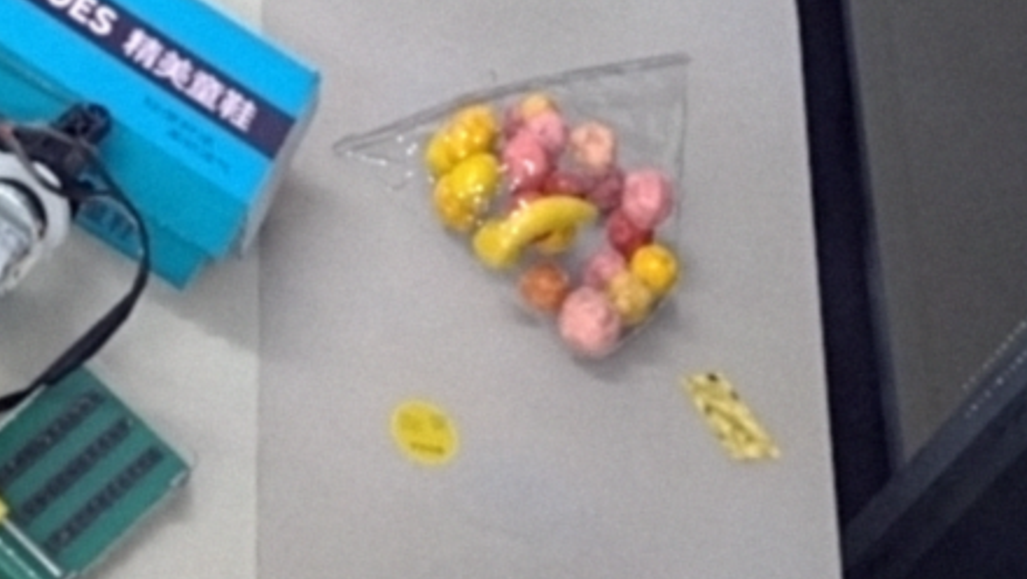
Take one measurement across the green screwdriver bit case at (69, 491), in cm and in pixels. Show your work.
True size: about 10.0 cm
Endpoints: (4, 420), (119, 546)
Apparent size = sqrt((119 - 4)^2 + (546 - 420)^2) = 171 px
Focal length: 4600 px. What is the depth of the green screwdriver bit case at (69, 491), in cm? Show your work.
Distance = focal length * true size / apparent size = 4600 * 10.0 / 171 = 269.0 cm
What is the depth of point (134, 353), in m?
2.819
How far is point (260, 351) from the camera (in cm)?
286.0
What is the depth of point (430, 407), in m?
2.885
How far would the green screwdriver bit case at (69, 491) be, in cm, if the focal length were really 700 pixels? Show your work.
Distance = focal length * true size / apparent size = 700 * 10.0 / 171 = 40.9 cm
